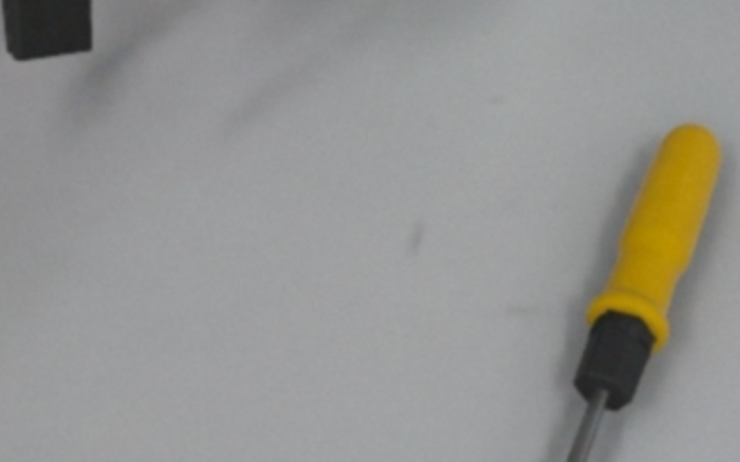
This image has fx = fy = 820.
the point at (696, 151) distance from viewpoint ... 8.5 inches
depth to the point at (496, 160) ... 10.0 inches
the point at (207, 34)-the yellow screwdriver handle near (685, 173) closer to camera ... the yellow screwdriver handle near (685, 173)
